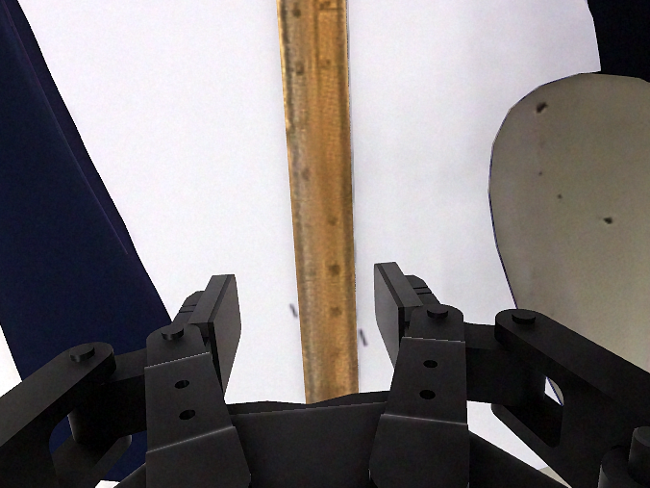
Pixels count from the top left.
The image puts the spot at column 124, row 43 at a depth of 21cm.
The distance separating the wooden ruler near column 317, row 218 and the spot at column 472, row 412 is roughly 15cm.
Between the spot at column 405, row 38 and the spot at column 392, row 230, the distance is 9cm.
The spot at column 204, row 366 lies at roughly 9cm from the camera.
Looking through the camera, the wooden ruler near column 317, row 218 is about 24cm away.
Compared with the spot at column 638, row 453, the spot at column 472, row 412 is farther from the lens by 21cm.
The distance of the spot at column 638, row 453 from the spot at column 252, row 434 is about 6cm.
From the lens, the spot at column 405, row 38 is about 22cm away.
